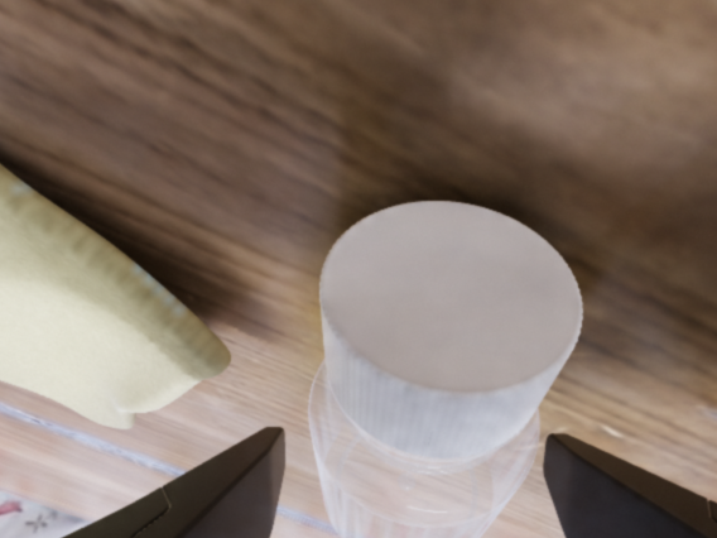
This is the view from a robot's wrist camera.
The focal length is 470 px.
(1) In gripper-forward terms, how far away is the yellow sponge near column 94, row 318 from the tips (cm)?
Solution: 2.5
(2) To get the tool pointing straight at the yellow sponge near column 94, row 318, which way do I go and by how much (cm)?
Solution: left: 8.5 / up: 2.5
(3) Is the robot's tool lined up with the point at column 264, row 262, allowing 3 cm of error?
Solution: No
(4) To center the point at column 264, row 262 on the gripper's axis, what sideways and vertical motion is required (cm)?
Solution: left: 3.5 / up: 4.2
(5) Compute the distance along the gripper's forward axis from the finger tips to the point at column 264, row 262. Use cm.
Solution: 1.0
